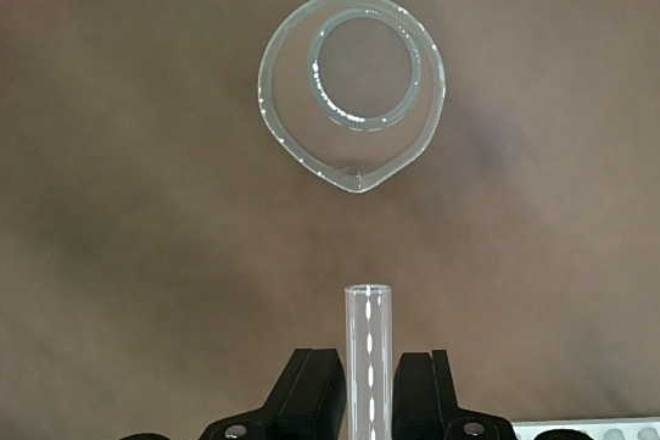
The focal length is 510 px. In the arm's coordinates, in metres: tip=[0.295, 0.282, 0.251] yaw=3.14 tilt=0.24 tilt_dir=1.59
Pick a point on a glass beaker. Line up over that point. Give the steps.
Glass beaker: at (344, 99)
Spot straight below the gripper: (384, 200)
Error right in the image ~ -0.023 m
Error up in the image ~ 0.065 m
Image right, in the arm's axes = (cos(yaw), sin(yaw)) = (cos(3.14), sin(3.14)) = (-1.000, 0.002)
Image up, in the arm's axes = (-sin(yaw), cos(yaw)) = (-0.002, -1.000)
Move = error right * image right + error up * image up = -0.023 * (-1.000, 0.002) + 0.065 * (-0.002, -1.000) = (0.023, -0.065) m
New position = tip + move = (0.295, 0.282) + (0.023, -0.065) = (0.318, 0.217) m
Distance to move = sqrt(0.023**2 + (-0.065)**2) = 0.069 m
Lined up to begin with (within 0.02 m)? 0.069 >= 0.02, so no
